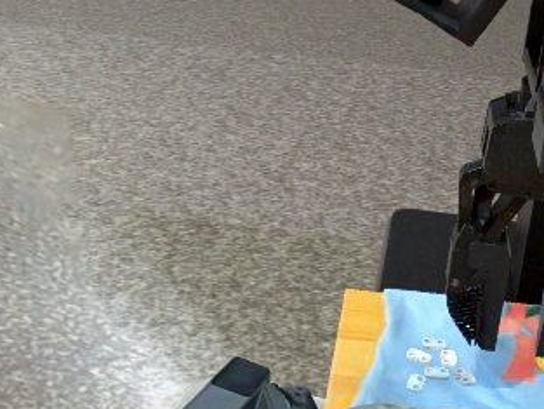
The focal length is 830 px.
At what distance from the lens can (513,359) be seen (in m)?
0.621

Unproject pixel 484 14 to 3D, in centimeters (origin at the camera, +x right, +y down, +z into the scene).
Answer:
(11.4, -10.2, 43.1)

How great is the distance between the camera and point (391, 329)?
64.9 centimetres

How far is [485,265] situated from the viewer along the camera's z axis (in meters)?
0.521

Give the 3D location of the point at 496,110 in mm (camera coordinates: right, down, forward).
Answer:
(137, -57, 493)

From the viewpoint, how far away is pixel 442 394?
0.582 metres

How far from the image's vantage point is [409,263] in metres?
1.331

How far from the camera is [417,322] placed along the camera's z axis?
26.04 inches

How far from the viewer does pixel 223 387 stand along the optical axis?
89.2cm

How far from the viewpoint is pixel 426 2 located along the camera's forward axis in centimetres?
44.9

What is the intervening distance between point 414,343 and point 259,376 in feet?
1.004

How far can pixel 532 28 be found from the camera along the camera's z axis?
0.506 m

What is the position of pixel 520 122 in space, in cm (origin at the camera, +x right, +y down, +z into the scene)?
(14.4, -4.7, 46.5)
